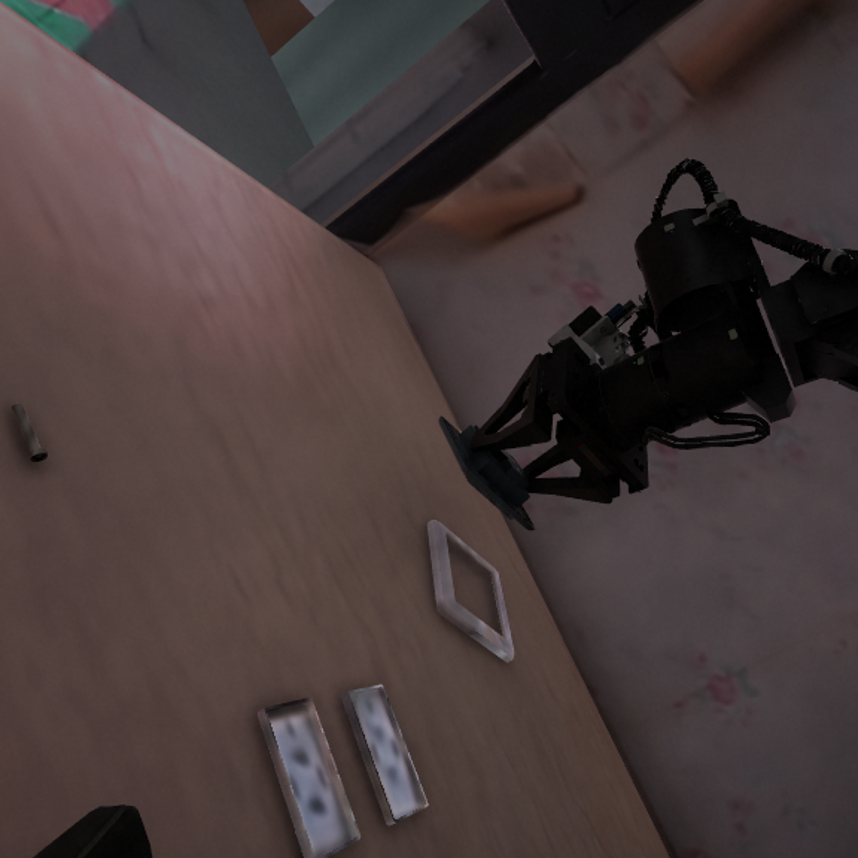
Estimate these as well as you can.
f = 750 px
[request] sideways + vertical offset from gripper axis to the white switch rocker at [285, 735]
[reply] It's 9.4 centimeters to the left and 16.9 centimeters down.
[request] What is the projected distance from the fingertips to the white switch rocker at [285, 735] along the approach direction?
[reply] I'd say 16.9 centimeters.
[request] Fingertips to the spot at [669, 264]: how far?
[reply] Roughly 42.2 centimeters.
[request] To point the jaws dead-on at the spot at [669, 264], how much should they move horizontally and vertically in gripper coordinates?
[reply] Aligning the claw with the spot at [669, 264] in the gripper frame takes 10.2 centimeters to the right and 2.2 centimeters down.
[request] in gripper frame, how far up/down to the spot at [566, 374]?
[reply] In the gripper frame, the vertical correction needed to align with the spot at [566, 374] is 8.7 centimeters down.
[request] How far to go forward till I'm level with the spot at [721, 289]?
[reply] The spot at [721, 289] is 38.8 centimeters ahead.
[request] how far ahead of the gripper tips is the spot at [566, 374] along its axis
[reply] That'd be 38.4 centimeters.
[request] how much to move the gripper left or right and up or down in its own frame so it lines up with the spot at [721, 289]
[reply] Aligning the claw with the spot at [721, 289] in gripper coordinates takes 13.1 centimeters to the right and 3.3 centimeters down.
